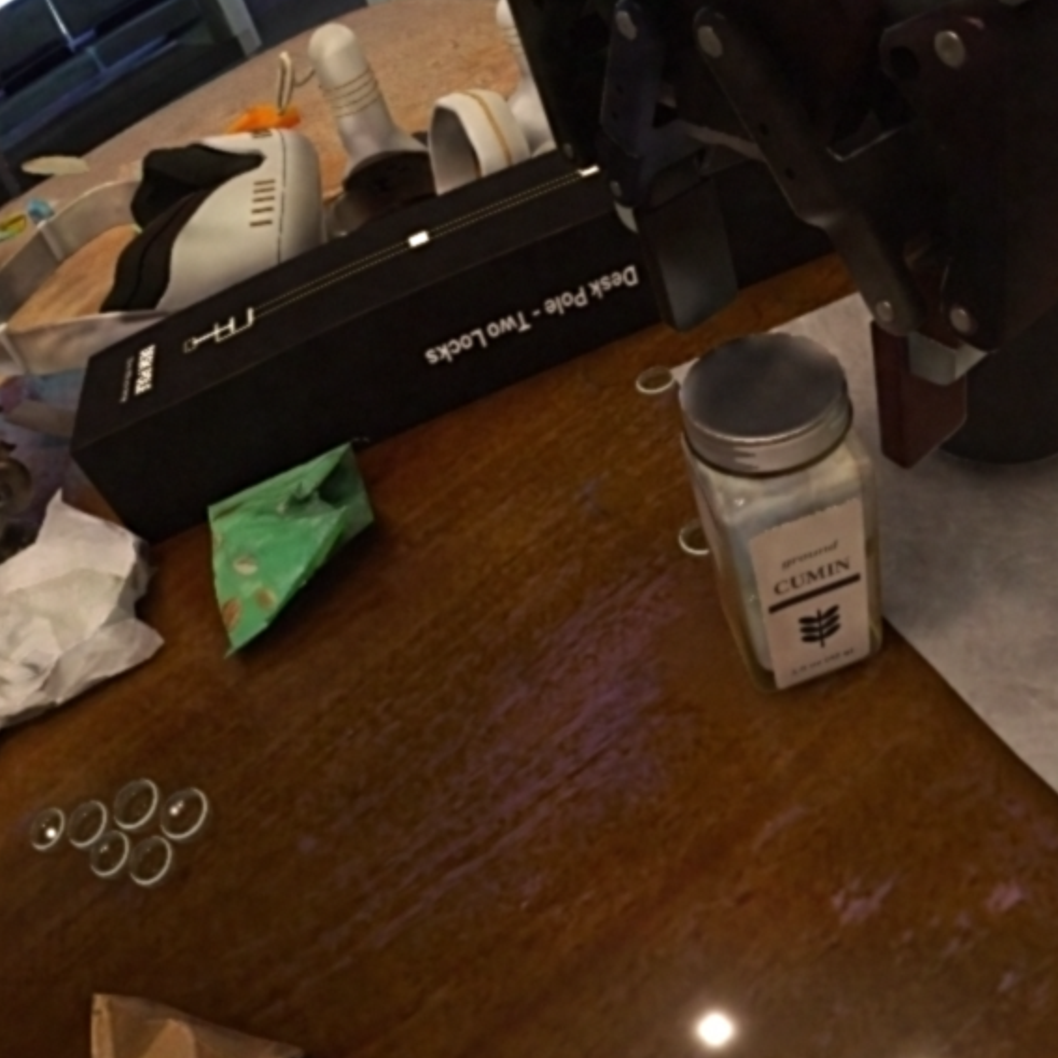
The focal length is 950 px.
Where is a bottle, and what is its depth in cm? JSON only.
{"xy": [788, 633], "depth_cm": 26.5}
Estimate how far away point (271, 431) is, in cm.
39.9
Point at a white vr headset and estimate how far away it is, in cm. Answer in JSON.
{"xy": [260, 196], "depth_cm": 46.0}
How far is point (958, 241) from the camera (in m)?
0.139
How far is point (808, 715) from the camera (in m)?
0.278
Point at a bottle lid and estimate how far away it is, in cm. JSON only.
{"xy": [803, 383], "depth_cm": 22.8}
